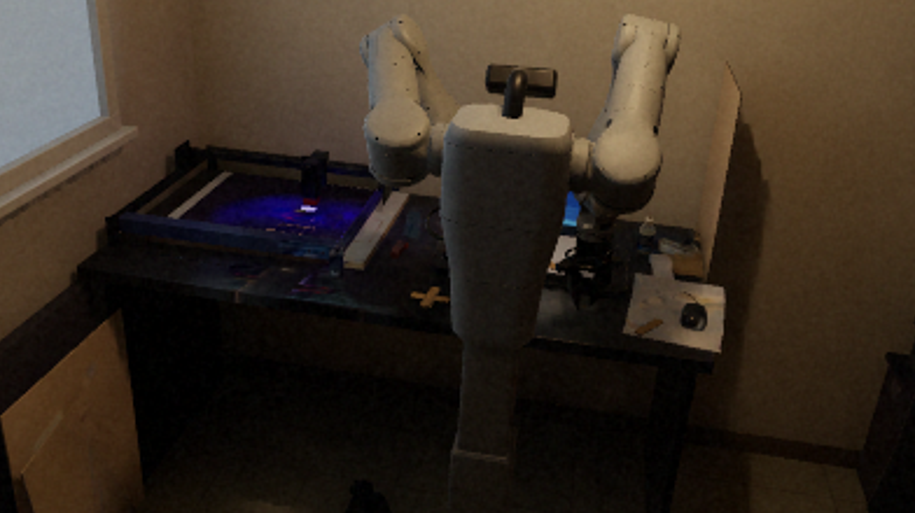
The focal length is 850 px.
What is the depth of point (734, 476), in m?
2.572
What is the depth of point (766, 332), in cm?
250.9
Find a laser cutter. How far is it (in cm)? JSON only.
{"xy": [122, 222], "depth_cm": 204.8}
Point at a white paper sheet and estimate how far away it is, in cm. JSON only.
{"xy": [657, 306], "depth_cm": 196.2}
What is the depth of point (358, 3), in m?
2.334
